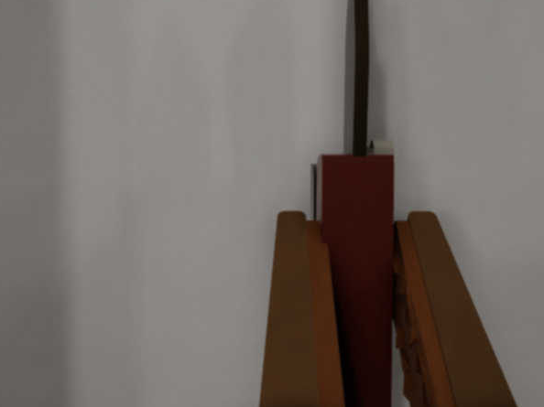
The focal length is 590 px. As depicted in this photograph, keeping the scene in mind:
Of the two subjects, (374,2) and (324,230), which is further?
(374,2)

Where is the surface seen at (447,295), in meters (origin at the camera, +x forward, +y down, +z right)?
(0.080, 0.012, 0.023)

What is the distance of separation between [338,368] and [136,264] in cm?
6.1

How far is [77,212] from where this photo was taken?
0.12 meters

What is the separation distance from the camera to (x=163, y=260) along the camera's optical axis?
0.12m

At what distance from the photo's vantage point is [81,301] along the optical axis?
0.12 metres

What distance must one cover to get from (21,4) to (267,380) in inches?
3.51

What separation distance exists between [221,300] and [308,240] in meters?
0.04

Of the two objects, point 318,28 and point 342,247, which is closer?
point 342,247

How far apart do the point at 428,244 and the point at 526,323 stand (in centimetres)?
5.3

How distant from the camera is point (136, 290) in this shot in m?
0.12

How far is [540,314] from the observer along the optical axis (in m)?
0.12

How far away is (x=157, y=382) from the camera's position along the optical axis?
0.12 m

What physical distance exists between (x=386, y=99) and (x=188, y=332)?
0.06 metres

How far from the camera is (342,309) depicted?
8.8 centimetres

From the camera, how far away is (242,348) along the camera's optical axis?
12.3cm

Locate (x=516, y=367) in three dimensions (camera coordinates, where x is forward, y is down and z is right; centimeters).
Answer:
(12.6, 3.5, 5.2)

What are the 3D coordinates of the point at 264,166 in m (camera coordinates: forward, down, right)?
(0.120, -0.008, -0.002)

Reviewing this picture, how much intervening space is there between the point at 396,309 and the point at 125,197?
0.196 feet

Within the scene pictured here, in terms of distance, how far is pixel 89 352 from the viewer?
0.12 meters

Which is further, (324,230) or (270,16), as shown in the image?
(270,16)
